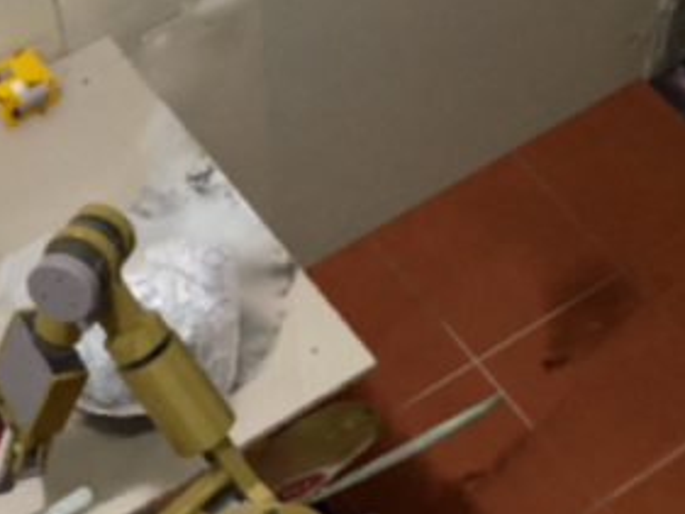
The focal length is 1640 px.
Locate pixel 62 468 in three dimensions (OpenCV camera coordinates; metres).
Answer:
(-0.314, 0.237, 1.826)

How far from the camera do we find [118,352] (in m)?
1.472

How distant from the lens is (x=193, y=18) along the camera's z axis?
2.265 meters

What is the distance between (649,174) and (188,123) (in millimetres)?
1033

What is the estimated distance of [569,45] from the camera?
295.4 cm

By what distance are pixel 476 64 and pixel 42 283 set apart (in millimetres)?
1509

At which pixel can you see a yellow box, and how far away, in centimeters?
(18,93), 205.9 centimeters

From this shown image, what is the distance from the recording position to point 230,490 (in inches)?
61.82

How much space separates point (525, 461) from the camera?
274.3cm

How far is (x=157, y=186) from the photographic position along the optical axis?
2.046 metres

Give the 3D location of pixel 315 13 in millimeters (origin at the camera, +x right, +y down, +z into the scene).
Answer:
(-39, -356, 2427)

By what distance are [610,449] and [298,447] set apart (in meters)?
0.784

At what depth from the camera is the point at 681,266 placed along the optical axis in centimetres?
296.6

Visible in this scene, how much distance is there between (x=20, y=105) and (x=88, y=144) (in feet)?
0.321

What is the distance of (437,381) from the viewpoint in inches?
111.40
